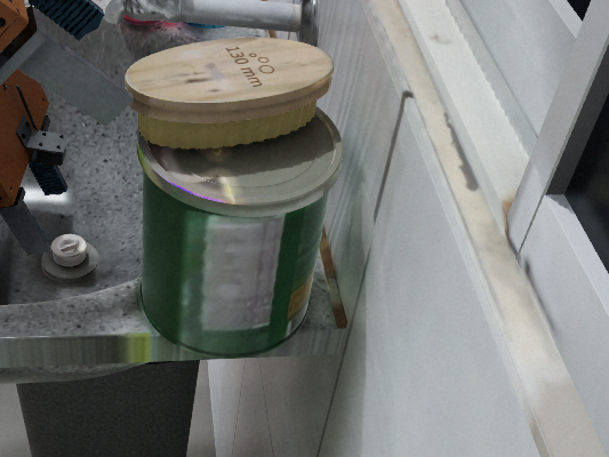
**how far is it the white sink plug at pixel (63, 256) to the wooden scrub brush at pixel (251, 104)
Report lengths in centimetres.**
about 43.1 cm

**Farther one, the white sink plug at pixel (63, 256) or the wooden scrub brush at pixel (251, 104)?**
the white sink plug

**distance from camera to the surface at (73, 169), in centimetres?**
about 97.8 cm

**How far off is the green tin can at pixel (227, 189) from whoever took this picture, in centimetres?**
about 52.6 cm

**Which of the surface at (549, 202) and the surface at (62, 387) is at the greater distance from the camera?**
the surface at (62, 387)

**Which is closer: the surface at (42, 313), the surface at (242, 200)?**
the surface at (242, 200)

**Depth reading at the surface at (123, 114), in centimetres?**
about 97.7 cm

